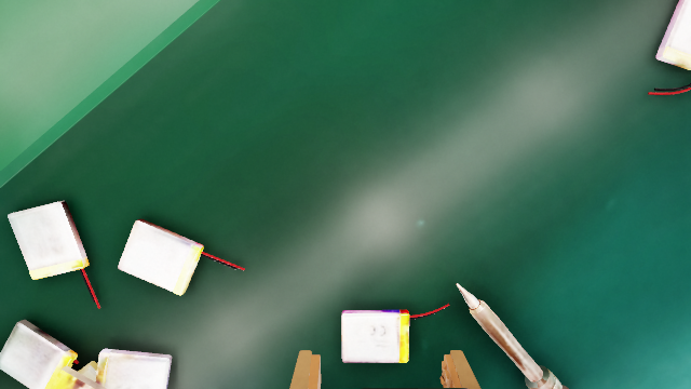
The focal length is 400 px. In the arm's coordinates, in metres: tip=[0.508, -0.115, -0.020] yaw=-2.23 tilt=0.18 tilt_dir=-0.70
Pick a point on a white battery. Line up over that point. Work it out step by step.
White battery: pixel (379, 341)
Going straight down, the gripper lands at: (375, 336)
Gap right in the picture ≈ 0.001 m
Gap up in the picture ≈ -0.002 m
Picture right, in the arm's axes = (cos(yaw), sin(yaw)) = (cos(-2.23), sin(-2.23)) = (-0.612, -0.790)
Picture up, in the arm's axes = (-sin(yaw), cos(yaw)) = (0.790, -0.612)
Move = gap right · picture right + gap up · picture up = 0.001 · (-0.612, -0.790) + (-0.002) · (0.790, -0.612) = (-0.002, 0.000) m
Goal = tip + move = (0.508, -0.115) + (-0.002, 0.000) = (0.506, -0.115) m
Distance to move = √((-0.002)² + 0.000²) = 0.002 m
Lined up before the move (within 0.02 m)? 0.002 < 0.02, so yes
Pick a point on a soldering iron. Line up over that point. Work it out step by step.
Soldering iron: pixel (515, 350)
Going straight down, the gripper lands at: (375, 336)
Gap right in the picture ≈ 0.053 m
Gap up in the picture ≈ -0.002 m
Picture right, in the arm's axes = (cos(yaw), sin(yaw)) = (cos(-2.23), sin(-2.23)) = (-0.612, -0.790)
Picture up, in the arm's axes = (-sin(yaw), cos(yaw)) = (0.790, -0.612)
Move = gap right · picture right + gap up · picture up = 0.053 · (-0.612, -0.790) + (-0.002) · (0.790, -0.612) = (-0.034, -0.041) m
Goal = tip + move = (0.508, -0.115) + (-0.034, -0.041) = (0.474, -0.156) m
Distance to move = √((-0.034)² + (-0.041)²) = 0.053 m
Lined up before the move (within 0.02 m)? 0.053 ≥ 0.02, so no
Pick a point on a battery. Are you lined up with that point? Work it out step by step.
Battery: pixel (50, 253)
Going straight down, the gripper lands at: (375, 336)
Gap right in the picture ≈ -0.127 m
Gap up in the picture ≈ 0.036 m
Picture right, in the arm's axes = (cos(yaw), sin(yaw)) = (cos(-2.23), sin(-2.23)) = (-0.612, -0.790)
Picture up, in the arm's axes = (-sin(yaw), cos(yaw)) = (0.790, -0.612)
Move = gap right · picture right + gap up · picture up = -0.127 · (-0.612, -0.790) + 0.036 · (0.790, -0.612) = (0.106, 0.078) m
Goal = tip + move = (0.508, -0.115) + (0.106, 0.078) = (0.614, -0.037) m
Distance to move = √(0.106² + 0.078²) = 0.132 m
Lined up (within 0.02 m)? 0.132 ≥ 0.02, so no
